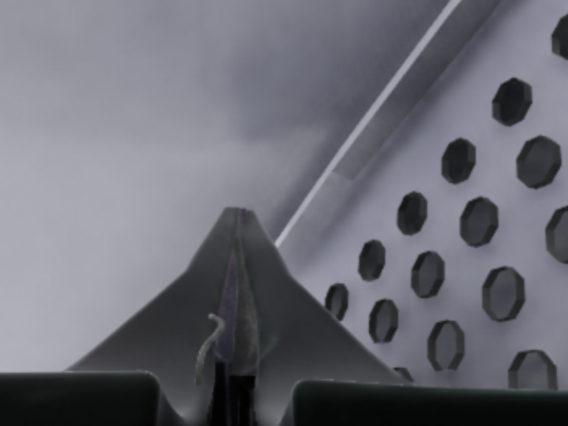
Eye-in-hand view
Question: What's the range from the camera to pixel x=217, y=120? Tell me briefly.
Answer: It's 6.5 inches away.

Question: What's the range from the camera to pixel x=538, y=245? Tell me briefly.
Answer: It's 4.6 inches away.

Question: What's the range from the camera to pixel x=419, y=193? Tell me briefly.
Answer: It's 5.9 inches away.

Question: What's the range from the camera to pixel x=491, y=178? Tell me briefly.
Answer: It's 5.2 inches away.

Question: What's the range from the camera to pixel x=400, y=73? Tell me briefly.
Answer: It's 5.7 inches away.

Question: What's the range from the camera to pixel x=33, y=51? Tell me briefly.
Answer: It's 6.2 inches away.

